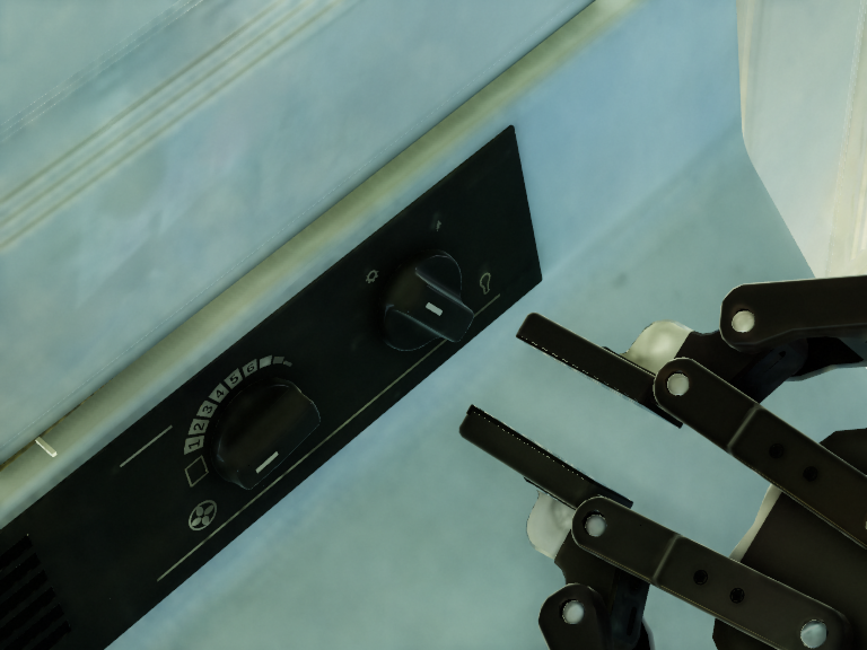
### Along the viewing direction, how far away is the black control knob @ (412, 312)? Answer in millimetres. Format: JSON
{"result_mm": 513}

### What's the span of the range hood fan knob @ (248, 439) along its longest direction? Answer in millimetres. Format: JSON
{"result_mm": 26}

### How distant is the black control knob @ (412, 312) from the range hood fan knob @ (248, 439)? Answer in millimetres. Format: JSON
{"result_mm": 48}

